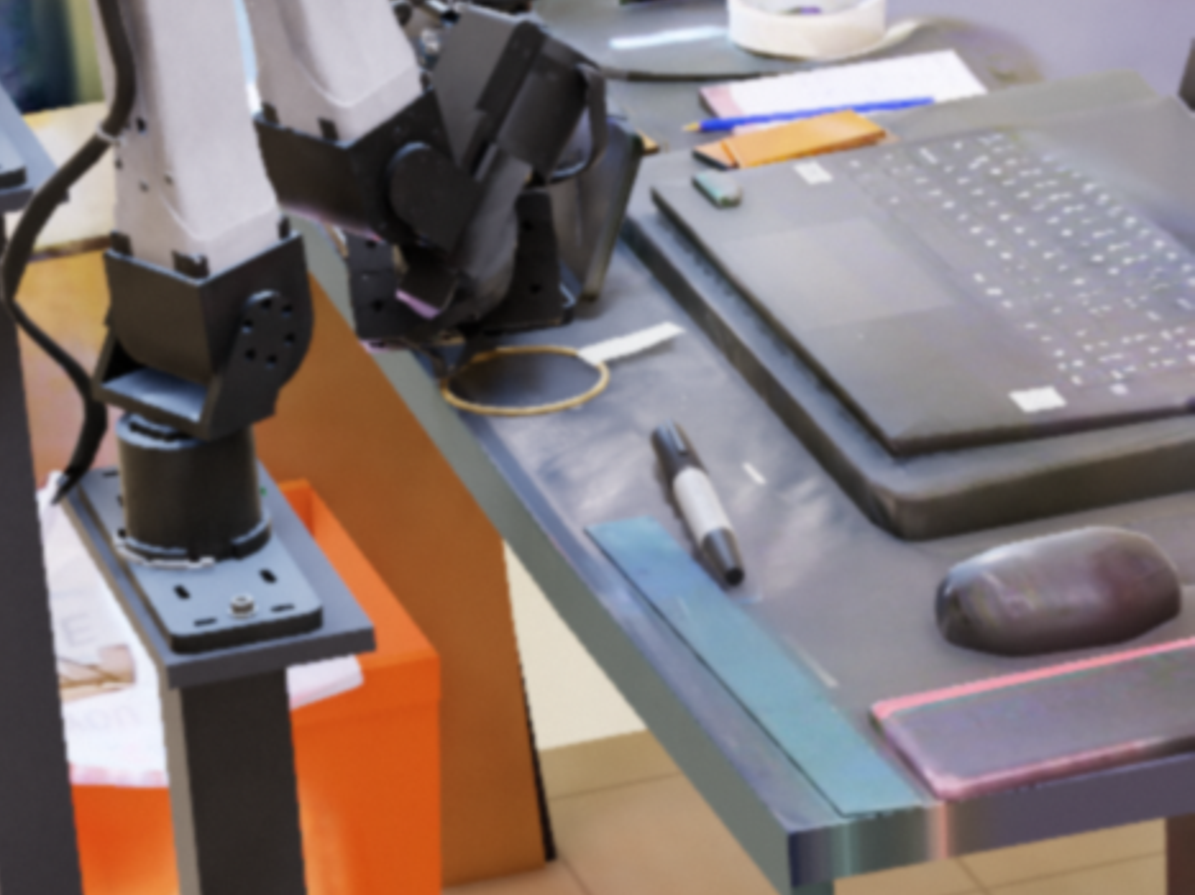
Estimate the real-world distance between the white masking tape roll seen at (855,6) and the black laptop seen at (873,254). Report lengths in m. Answer in JSON.
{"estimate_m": 0.41}
How big is the black mouse along its longest side in m? Answer in JSON.
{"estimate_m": 0.10}
How far from the camera would you say the red-edged dark slab is in m? Answer in JSON.
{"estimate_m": 2.16}
From this vantage point, how far off is the black mouse in m? Answer in JSON.
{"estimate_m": 2.23}
